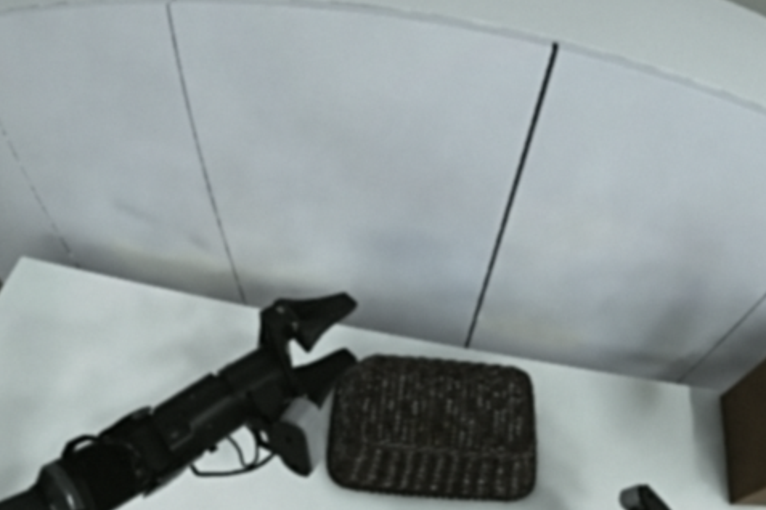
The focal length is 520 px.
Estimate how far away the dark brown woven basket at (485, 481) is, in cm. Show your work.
Actual size: about 19.4 cm
Edges: (428, 498), (439, 357)
Size in the image = sqrt((439 - 428)^2 + (498 - 357)^2) = 141 px
Distance from the camera = focal length * actual size / size in the image = 520 * 19.4 / 141 = 71.5 cm
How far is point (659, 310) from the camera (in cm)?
77.6
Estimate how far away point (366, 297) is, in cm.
85.4
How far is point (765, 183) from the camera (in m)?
0.544
